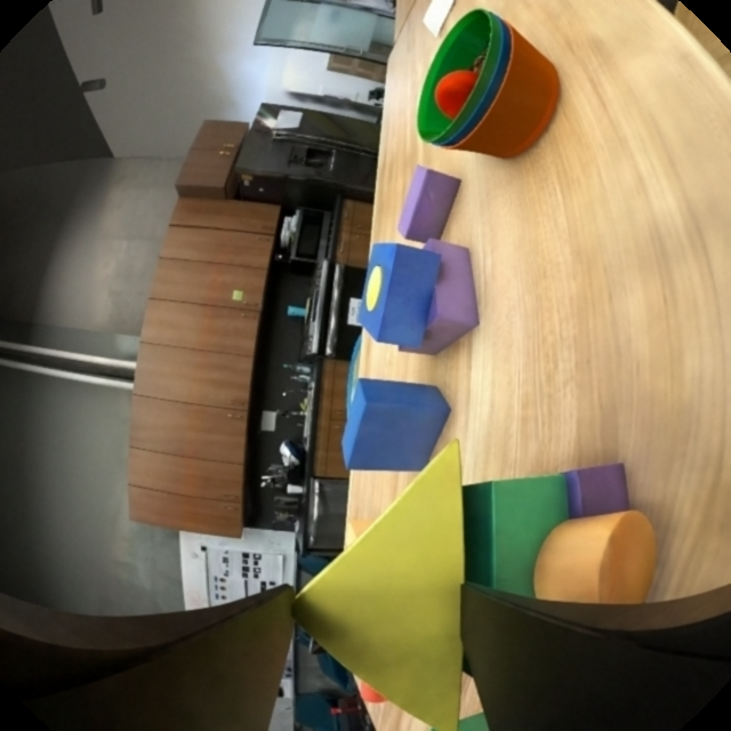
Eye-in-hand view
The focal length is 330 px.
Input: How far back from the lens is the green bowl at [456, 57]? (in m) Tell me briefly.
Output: From where the picture was taken, the green bowl at [456, 57] is about 0.186 m away.
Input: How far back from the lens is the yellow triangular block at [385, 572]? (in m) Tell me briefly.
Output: Measured from the camera, the yellow triangular block at [385, 572] is 0.079 m away.
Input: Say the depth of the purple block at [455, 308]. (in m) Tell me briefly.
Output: Looking through the camera, the purple block at [455, 308] is about 0.239 m away.
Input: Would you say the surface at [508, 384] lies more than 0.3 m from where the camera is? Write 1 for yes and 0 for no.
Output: 0
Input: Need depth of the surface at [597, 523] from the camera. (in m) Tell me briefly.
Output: Seen from the camera, the surface at [597, 523] lies at a depth of 0.079 m.
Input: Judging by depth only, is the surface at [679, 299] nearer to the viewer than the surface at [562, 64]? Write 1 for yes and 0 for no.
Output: 1
